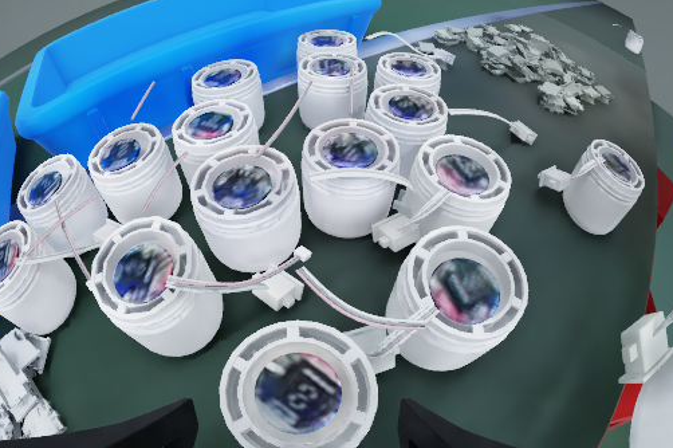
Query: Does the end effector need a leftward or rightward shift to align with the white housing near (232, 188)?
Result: It's left for the white housing near (232, 188).
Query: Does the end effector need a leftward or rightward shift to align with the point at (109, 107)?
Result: It's left for the point at (109, 107).
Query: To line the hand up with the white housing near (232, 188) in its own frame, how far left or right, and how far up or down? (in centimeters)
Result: It's 3.3 cm to the left and 7.3 cm up in the gripper's frame.
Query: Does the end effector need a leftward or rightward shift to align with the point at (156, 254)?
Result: It's left for the point at (156, 254).
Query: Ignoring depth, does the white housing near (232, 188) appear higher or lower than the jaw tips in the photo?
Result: The white housing near (232, 188) is higher in the photo.
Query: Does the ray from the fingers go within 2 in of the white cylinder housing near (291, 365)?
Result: Yes.
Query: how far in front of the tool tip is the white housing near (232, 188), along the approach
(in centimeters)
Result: Still 6.3 cm.
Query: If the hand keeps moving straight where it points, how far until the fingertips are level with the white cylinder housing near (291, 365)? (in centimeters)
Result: 0.9 cm in the pointing direction.
